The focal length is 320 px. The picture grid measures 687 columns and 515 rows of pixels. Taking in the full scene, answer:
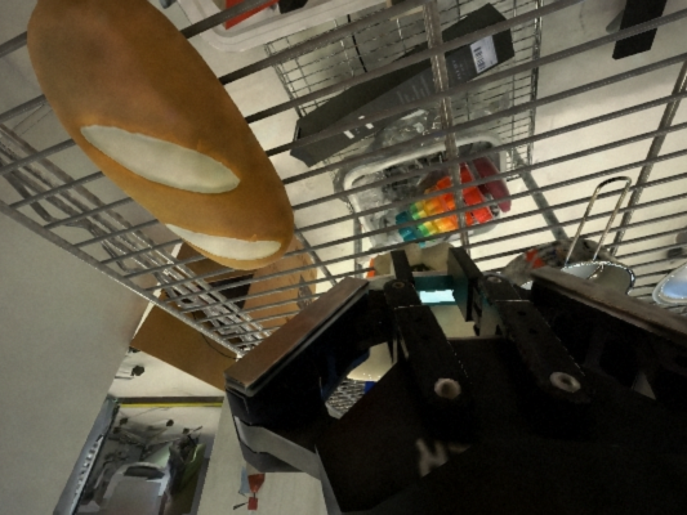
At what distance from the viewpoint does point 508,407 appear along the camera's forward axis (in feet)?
0.23

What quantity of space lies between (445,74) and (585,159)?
1.12 m

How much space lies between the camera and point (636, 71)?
0.14 meters

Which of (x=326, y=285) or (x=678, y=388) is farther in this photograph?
(x=326, y=285)

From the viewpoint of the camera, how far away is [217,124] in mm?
128

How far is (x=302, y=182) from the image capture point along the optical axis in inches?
42.44

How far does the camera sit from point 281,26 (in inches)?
19.17

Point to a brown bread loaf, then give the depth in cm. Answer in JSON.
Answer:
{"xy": [155, 103], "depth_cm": 11.4}

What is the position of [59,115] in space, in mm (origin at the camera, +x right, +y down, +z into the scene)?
(-98, -49, 120)

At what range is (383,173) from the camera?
747 mm

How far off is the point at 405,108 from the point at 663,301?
33.0 centimetres

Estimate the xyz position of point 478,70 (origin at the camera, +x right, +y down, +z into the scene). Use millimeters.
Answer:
(248, -342, 569)

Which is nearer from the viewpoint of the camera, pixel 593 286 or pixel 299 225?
pixel 593 286

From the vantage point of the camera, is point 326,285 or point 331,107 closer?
point 331,107

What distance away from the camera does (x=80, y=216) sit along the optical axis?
8.77 inches

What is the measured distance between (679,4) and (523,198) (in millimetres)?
579

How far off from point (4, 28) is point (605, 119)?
1.16 m

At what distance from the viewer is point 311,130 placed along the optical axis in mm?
695
